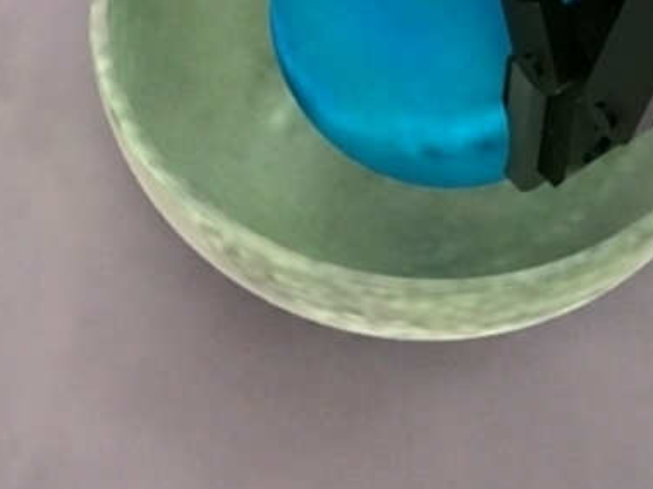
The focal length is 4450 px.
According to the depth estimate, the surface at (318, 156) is 0.818 metres from the camera.
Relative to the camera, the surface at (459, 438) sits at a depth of 0.798 metres.
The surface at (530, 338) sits 0.810 metres from the camera.
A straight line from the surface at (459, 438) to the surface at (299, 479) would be 0.030 metres long.
